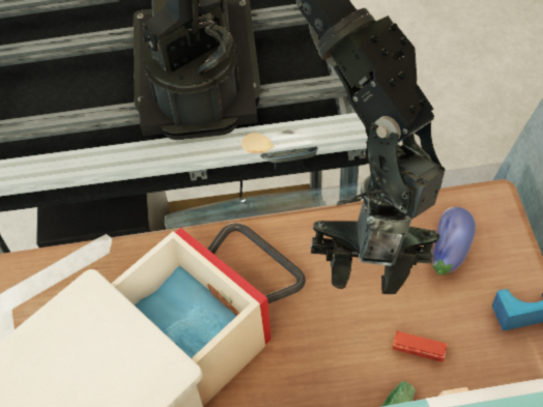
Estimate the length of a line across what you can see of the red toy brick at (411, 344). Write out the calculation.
Actual size ≈ 4.8 cm
Edge pixels: (393, 339), (445, 353)
Apparent size = √((445 - 393)² + (353 - 339)²) = 54 px
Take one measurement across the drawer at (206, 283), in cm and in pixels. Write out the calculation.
Actual size ≈ 14.0 cm
Edge pixels: (166, 237), (262, 349)
Apparent size = √((262 - 166)² + (349 - 237)²) = 148 px
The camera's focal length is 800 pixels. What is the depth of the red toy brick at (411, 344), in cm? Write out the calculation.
Distance = focal length · actual size / apparent size = 800 · 4.8 / 54 = 71.1 cm
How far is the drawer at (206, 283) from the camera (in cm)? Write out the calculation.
Distance = focal length · actual size / apparent size = 800 · 14.0 / 148 = 75.7 cm
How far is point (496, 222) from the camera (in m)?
0.817
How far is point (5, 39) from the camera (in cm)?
110.1
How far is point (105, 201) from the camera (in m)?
1.137
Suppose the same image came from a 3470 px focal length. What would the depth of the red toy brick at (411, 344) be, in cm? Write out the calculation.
Distance = focal length · actual size / apparent size = 3470 · 4.8 / 54 = 308.4 cm
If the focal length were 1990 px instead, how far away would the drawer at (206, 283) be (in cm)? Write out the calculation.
Distance = focal length · actual size / apparent size = 1990 · 14.0 / 148 = 188.2 cm
